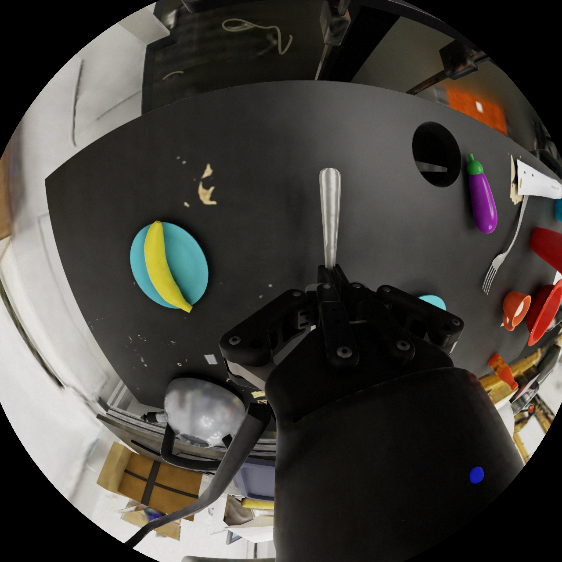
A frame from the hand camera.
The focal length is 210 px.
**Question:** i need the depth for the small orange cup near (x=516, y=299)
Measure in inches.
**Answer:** 7.4 inches or so.

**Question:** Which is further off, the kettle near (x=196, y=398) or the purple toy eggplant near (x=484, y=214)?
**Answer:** I think the kettle.

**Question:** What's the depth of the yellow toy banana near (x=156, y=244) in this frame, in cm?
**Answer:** The yellow toy banana near (x=156, y=244) sits about 17.5 centimeters away.

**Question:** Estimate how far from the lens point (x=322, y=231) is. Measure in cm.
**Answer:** The camera is 19.0 centimeters from point (x=322, y=231).

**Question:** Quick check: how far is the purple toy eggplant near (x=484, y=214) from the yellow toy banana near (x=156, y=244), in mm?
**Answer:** Around 343 millimeters.

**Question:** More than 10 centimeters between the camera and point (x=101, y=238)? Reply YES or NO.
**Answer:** YES

